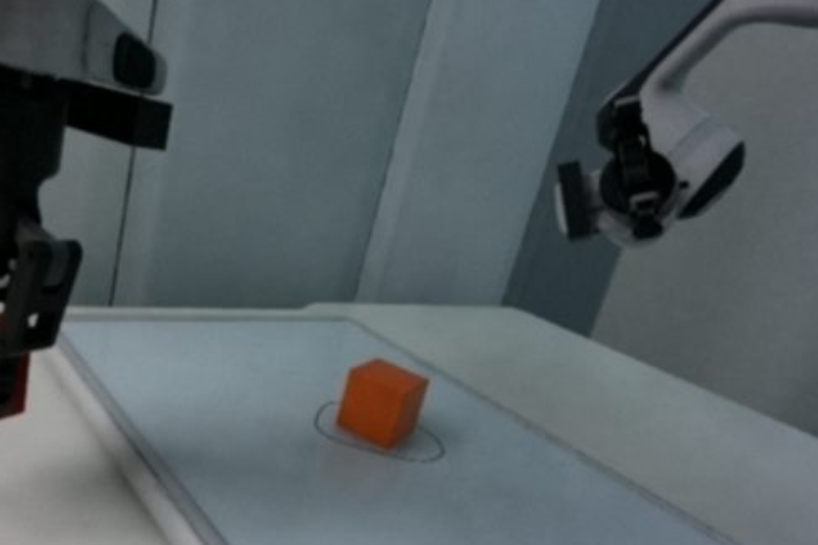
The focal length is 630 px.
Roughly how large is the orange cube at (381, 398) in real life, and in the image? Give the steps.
Real size ≈ 6.8 cm
Opposite edges: (365, 438), (396, 365)
Size in the image = √((396 - 365)² + (438 - 365)²) = 79 px
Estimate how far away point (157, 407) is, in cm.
47.4
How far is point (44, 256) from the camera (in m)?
0.274
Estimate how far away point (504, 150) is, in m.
1.108
